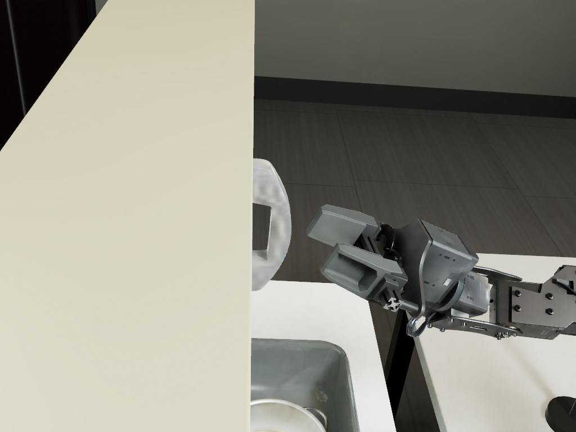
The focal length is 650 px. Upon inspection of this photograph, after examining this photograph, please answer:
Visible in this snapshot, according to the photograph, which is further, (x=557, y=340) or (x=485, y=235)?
(x=485, y=235)

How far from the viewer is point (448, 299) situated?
45.6 centimetres

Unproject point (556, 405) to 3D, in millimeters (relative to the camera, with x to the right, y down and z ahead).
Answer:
(368, 259, 884)

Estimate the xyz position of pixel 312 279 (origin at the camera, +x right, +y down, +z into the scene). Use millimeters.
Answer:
(67, 176, 1781)

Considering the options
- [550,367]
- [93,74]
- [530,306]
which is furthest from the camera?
[550,367]

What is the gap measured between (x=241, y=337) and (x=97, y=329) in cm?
4.8

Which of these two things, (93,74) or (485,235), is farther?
(485,235)

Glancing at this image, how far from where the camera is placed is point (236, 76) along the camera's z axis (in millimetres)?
417

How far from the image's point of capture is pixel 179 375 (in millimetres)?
202

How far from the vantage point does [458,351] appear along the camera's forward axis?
974mm

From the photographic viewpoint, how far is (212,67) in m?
0.428

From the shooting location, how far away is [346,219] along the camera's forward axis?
44.4 cm

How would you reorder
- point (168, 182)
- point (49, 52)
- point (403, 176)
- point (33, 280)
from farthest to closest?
point (403, 176) → point (49, 52) → point (168, 182) → point (33, 280)

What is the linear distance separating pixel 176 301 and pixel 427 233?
246mm

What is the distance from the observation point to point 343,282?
414 mm

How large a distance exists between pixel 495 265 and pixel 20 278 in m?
1.047

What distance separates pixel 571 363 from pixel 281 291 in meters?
0.465

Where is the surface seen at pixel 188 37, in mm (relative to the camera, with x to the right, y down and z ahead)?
(-73, -131, 474)

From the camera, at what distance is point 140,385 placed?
0.649ft

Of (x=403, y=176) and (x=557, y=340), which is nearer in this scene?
(x=557, y=340)

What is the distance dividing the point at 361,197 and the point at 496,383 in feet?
4.218

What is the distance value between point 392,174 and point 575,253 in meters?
0.667

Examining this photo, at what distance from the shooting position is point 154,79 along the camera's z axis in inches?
15.84
